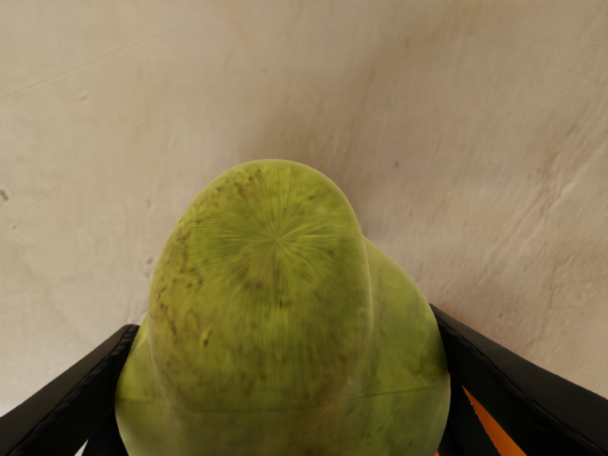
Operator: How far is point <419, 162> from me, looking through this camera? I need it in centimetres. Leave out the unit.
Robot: 14.0
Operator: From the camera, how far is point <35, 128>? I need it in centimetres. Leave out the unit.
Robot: 12.7
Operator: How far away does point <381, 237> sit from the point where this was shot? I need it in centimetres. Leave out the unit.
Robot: 14.5
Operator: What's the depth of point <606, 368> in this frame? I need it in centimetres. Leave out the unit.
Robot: 16.7
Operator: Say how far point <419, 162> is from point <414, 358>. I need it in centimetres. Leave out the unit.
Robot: 9.3
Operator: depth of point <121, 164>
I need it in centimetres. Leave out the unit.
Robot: 13.2
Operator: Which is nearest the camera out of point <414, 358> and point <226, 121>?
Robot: point <414, 358>
